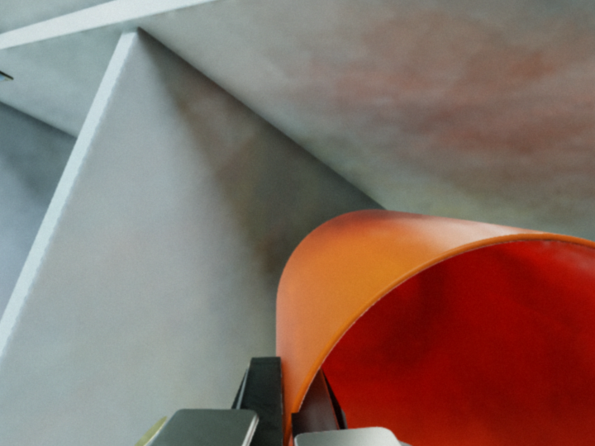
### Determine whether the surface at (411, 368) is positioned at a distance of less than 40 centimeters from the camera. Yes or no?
yes

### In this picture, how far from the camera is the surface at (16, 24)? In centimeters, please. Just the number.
19.6

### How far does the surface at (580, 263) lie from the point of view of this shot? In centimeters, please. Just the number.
9.0

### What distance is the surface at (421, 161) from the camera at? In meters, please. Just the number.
0.157

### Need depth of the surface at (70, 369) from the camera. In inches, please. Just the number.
5.1

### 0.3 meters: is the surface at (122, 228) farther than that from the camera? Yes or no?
no

